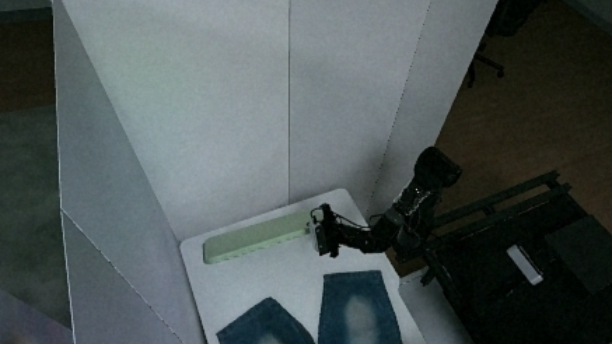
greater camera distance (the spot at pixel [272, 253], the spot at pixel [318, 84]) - the spot at pixel [272, 253]
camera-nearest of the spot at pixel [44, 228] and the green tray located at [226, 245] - the green tray located at [226, 245]
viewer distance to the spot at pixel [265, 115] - 41.6 in
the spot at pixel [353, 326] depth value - 42.3 in
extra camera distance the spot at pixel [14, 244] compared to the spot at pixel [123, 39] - 49.2 in
